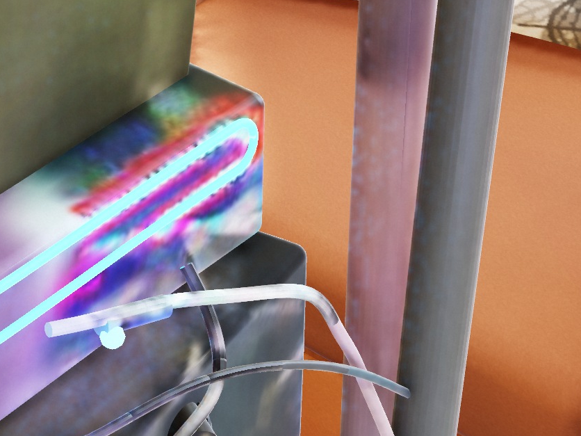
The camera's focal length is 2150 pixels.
Query: What's the z-distance of point (250, 291) from the camera?
Result: 77.0 cm
Query: What's the z-distance of point (127, 146) from the camera?
Result: 80.4 cm
Query: What's the z-distance of point (46, 51) from the camera?
Result: 76.7 cm
Query: What's the z-distance of point (239, 42) from the camera?
Result: 186.1 cm
Query: What's the z-distance of point (539, 365) from the camera?
Result: 152.7 cm
Query: What's the z-distance of point (206, 83) from the camera?
Result: 84.0 cm
